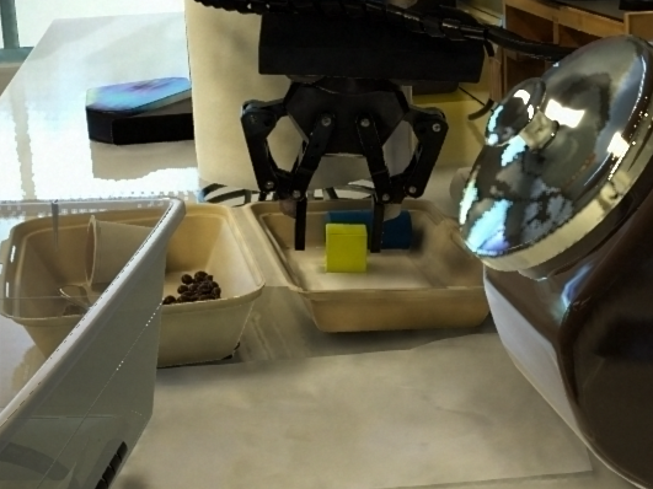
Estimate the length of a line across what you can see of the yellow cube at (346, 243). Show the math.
Physical size ~ 3.4 cm
Edge pixels: (346, 225), (346, 272)
Size in the image = 272 - 225 = 47 px
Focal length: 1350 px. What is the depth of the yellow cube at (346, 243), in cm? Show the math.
Distance from the camera = focal length * physical size / size in the image = 1350 * 3.4 / 47 = 97.7 cm
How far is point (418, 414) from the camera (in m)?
0.71
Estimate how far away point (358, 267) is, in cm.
93.6
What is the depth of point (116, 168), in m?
1.34
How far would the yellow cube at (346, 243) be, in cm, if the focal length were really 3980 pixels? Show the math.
Distance from the camera = focal length * physical size / size in the image = 3980 * 3.4 / 47 = 287.9 cm
